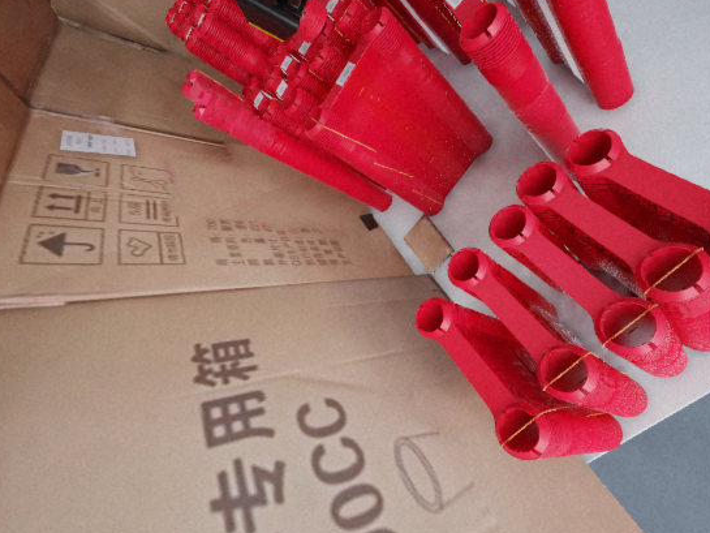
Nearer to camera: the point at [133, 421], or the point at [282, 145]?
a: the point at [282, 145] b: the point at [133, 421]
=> b
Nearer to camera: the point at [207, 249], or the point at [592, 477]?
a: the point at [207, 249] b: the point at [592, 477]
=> b
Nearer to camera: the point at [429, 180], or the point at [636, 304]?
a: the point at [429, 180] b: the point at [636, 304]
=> b
